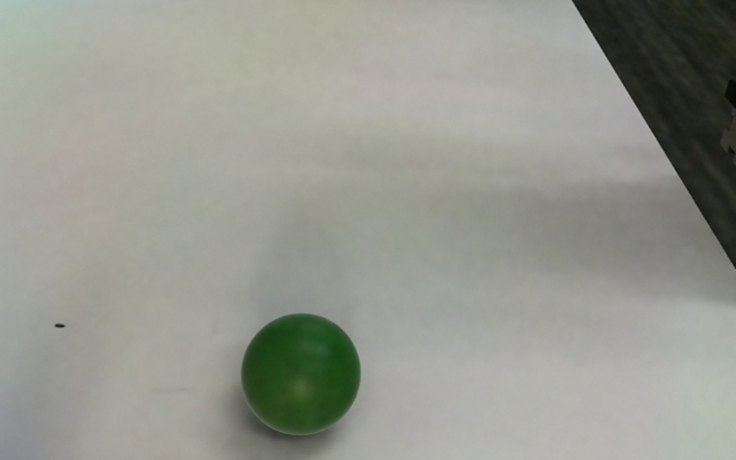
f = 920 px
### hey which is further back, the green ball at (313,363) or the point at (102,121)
the point at (102,121)

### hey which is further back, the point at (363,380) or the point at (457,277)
the point at (457,277)

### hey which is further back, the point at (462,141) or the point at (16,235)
the point at (462,141)

